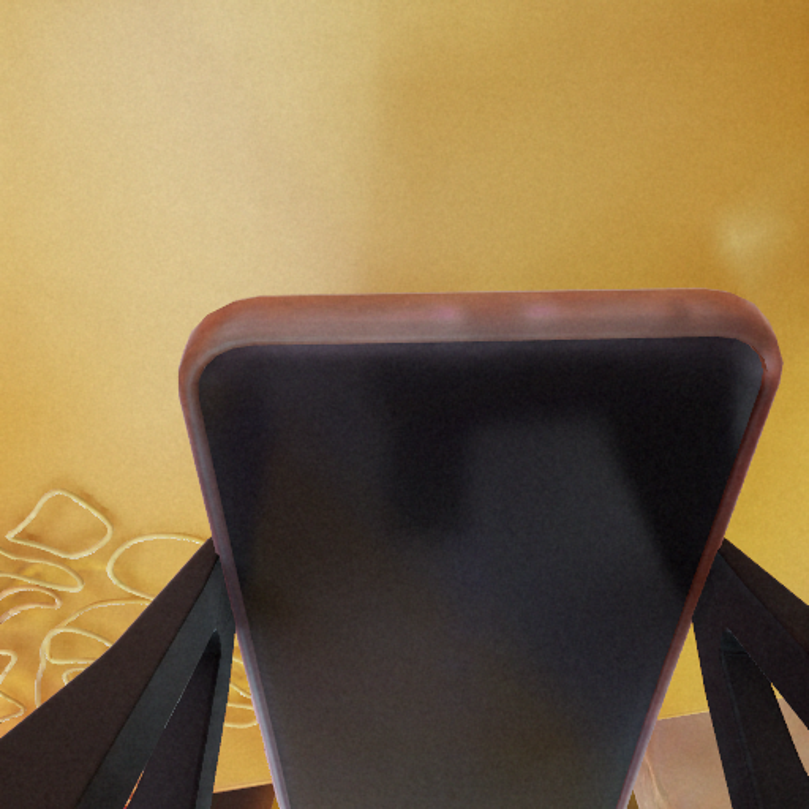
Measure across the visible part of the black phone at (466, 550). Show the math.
Actual size ≈ 7.7 cm
Opposite edges: (219, 554), (720, 547)
Apparent size = √((720 − 219)² + (554 − 547)²) = 501 px
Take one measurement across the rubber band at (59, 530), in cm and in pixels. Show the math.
Actual size ≈ 2.0 cm
Opposite edges: (35, 507), (86, 556)
Apparent size = √((86 − 35)² + (556 − 507)²) = 71 px
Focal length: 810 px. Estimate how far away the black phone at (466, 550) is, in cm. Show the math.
Distance from the camera = focal length × actual size ÷ apparent size = 810 × 7.7 ÷ 501 = 12.4 cm
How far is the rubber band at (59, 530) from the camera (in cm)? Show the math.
Distance from the camera = focal length × actual size ÷ apparent size = 810 × 2.0 ÷ 71 = 22.8 cm
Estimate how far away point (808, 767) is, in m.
0.320
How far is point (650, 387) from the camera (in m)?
0.104
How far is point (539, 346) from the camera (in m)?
0.099
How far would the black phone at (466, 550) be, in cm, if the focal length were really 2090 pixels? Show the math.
Distance from the camera = focal length × actual size ÷ apparent size = 2090 × 7.7 ÷ 501 = 32.1 cm
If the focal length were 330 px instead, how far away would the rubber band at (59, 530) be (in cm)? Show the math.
Distance from the camera = focal length × actual size ÷ apparent size = 330 × 2.0 ÷ 71 = 9.3 cm
